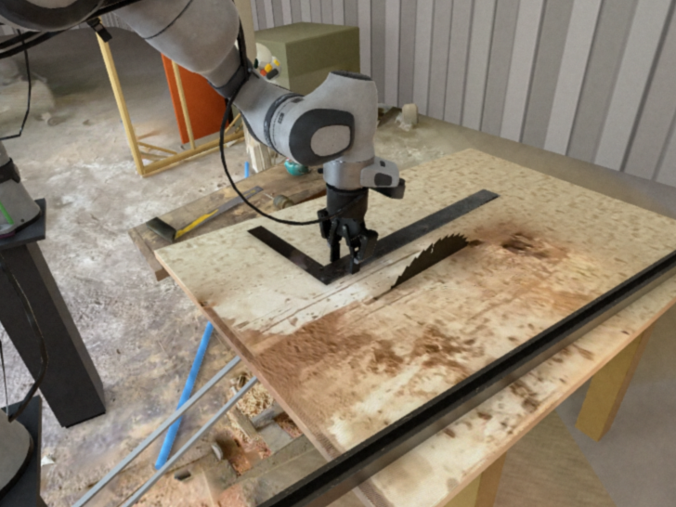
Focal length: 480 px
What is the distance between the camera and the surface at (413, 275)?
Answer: 0.91m
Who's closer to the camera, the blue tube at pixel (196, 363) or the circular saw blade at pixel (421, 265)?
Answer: the circular saw blade
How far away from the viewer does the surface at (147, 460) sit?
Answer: 1.37m
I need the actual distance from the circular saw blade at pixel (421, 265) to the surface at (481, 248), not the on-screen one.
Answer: 0.18m
